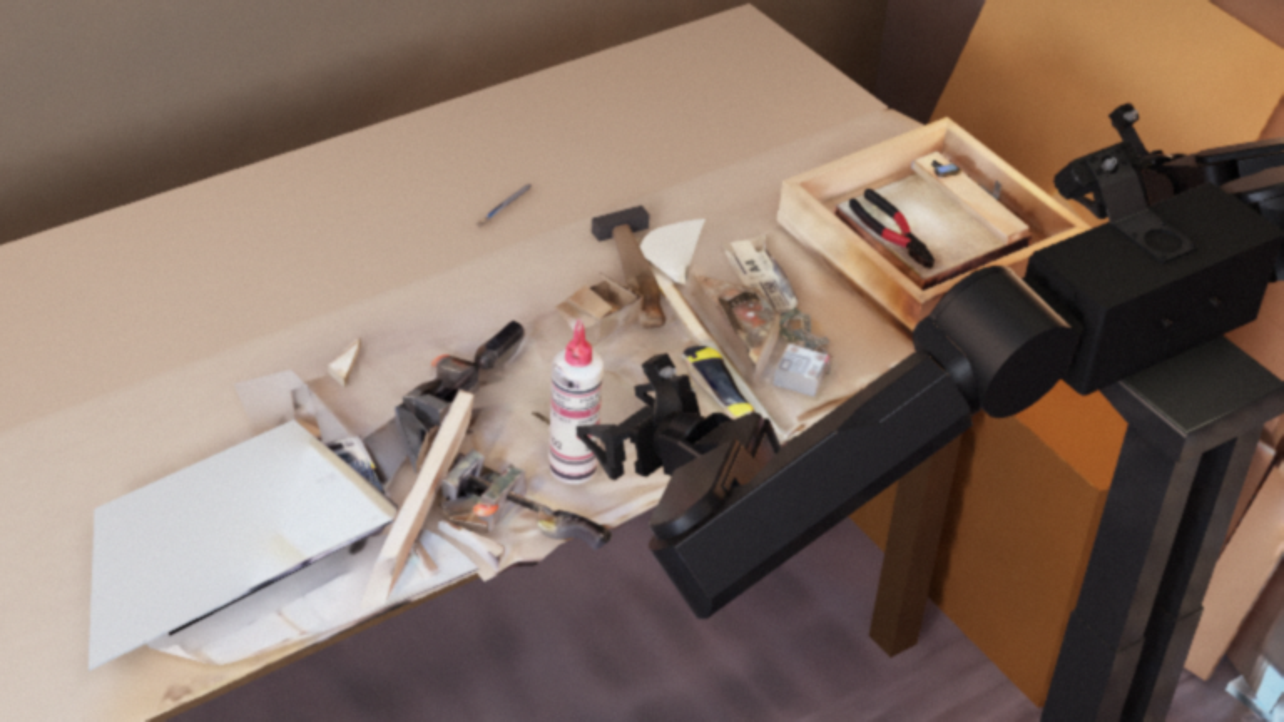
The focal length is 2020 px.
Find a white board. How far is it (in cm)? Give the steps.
Location: (166, 532)
Opposite edges: (91, 589), (348, 464)
Size in pixels = sqrt((348 - 91)**2 + (589 - 464)**2) = 286 px
Real size ~ 33.6 cm
Distance = focal length * real size / size in pixels = 2020 * 33.6 / 286 = 237.3 cm
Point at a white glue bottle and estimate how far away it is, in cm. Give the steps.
Location: (572, 406)
Opposite edges: (550, 415), (600, 417)
Size in pixels = sqrt((600 - 550)**2 + (417 - 415)**2) = 50 px
Real size ~ 6.0 cm
Distance = focal length * real size / size in pixels = 2020 * 6.0 / 50 = 242.4 cm
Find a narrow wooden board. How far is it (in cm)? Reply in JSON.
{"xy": [402, 540], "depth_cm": 232.2}
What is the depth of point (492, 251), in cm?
284.3
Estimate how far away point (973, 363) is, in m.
2.005
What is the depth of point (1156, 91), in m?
3.473
